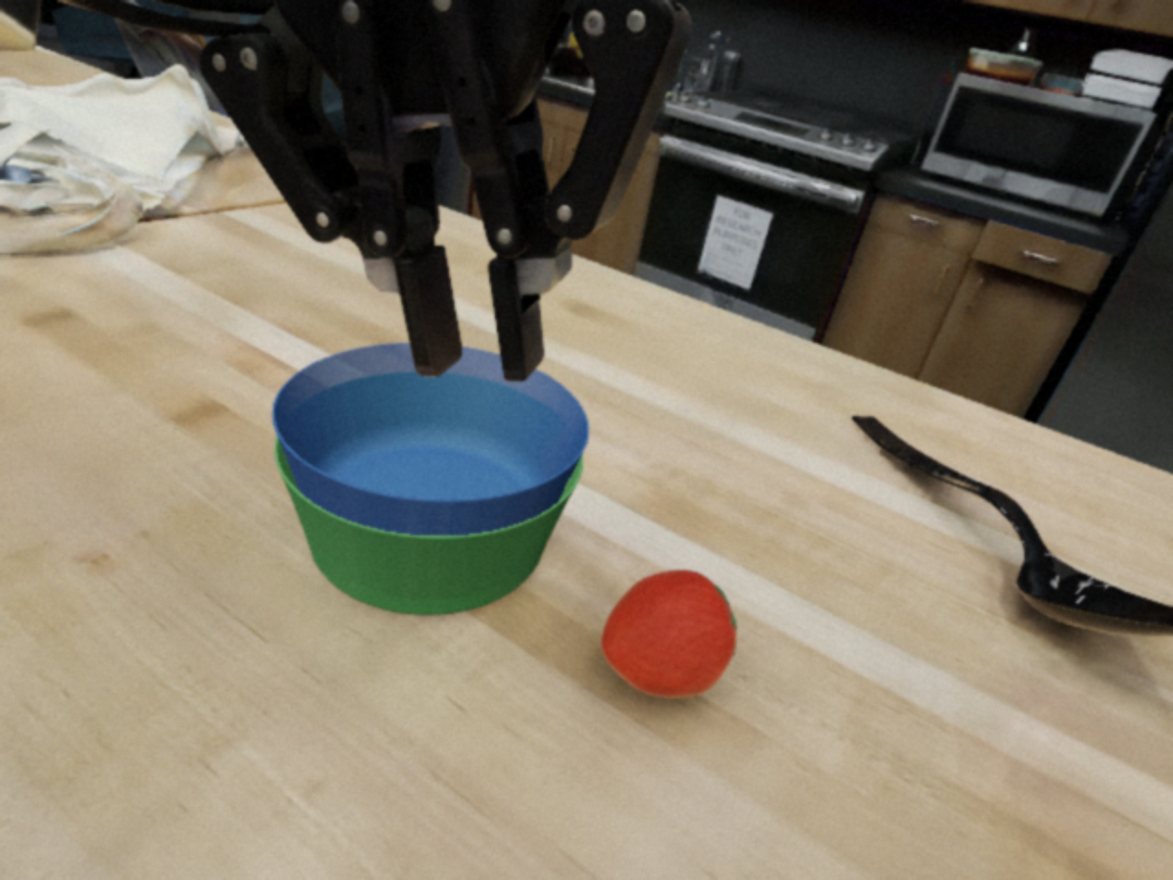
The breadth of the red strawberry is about 5 cm.
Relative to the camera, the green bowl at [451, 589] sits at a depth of 27 cm.
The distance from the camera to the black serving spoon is 35 cm.
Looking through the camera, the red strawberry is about 24 cm away.
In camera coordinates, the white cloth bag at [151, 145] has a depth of 61 cm.
